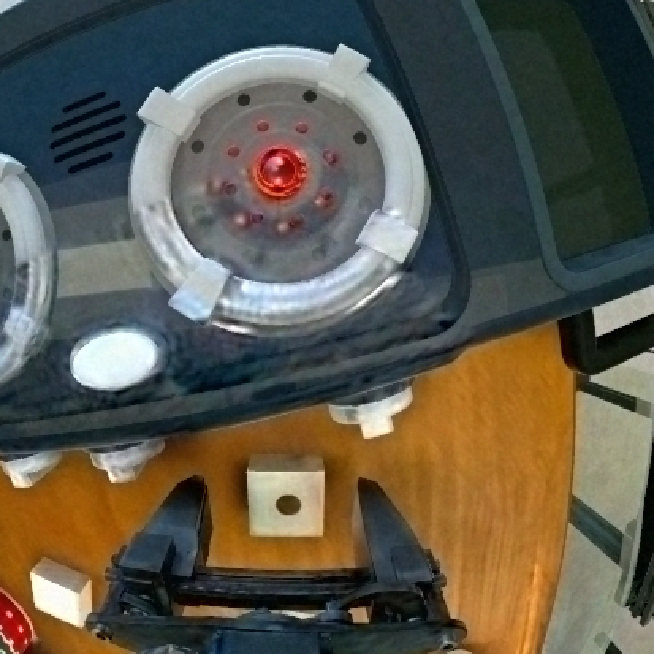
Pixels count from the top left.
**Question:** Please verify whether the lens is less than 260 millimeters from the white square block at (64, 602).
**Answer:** Yes.

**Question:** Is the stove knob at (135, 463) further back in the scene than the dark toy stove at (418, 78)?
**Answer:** Yes.

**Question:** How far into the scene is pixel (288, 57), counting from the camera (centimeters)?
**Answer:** 9.8 centimeters.

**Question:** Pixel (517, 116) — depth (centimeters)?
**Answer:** 10.9 centimeters.

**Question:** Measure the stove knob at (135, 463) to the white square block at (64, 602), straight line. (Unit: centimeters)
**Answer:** 11.8 centimeters.

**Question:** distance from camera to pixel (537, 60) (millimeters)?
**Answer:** 141 millimeters.

